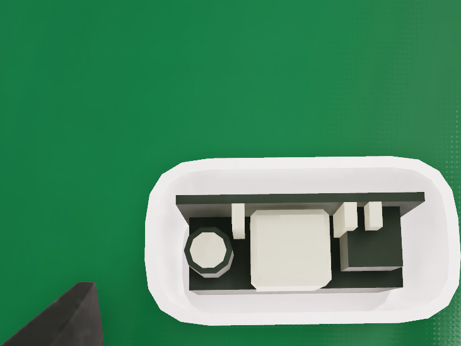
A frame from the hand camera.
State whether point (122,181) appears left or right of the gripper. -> left
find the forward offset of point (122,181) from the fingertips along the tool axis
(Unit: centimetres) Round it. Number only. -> 4
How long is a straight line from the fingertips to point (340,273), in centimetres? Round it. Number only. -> 1
